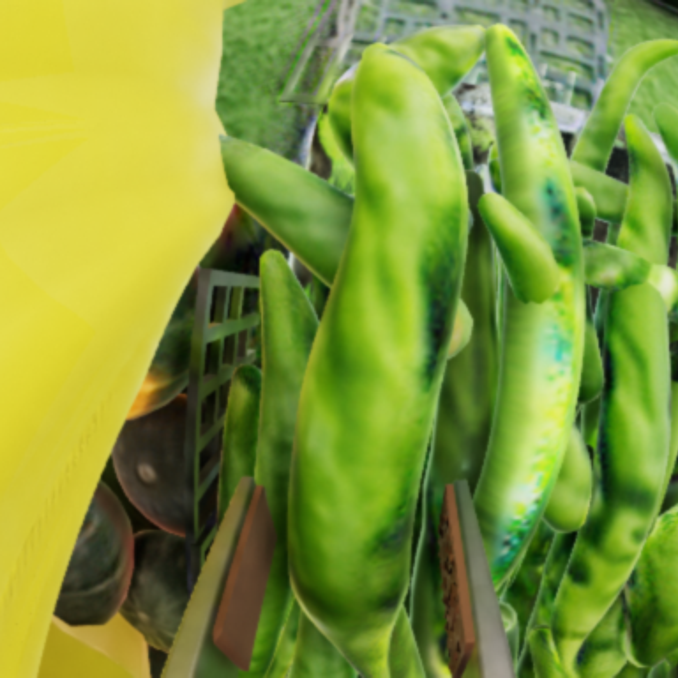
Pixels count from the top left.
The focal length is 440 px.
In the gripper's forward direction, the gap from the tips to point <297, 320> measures 4.7 centimeters.
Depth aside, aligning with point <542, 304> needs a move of 5.1 centimeters right and 5.7 centimeters up.
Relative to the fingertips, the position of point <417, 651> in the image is lower.
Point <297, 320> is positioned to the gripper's left.
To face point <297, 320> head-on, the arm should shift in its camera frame up.
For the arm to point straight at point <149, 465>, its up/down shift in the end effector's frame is 4.7 centimeters down.
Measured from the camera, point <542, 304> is 11.1 centimeters away.
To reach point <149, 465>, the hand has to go left.
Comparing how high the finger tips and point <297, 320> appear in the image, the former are lower.
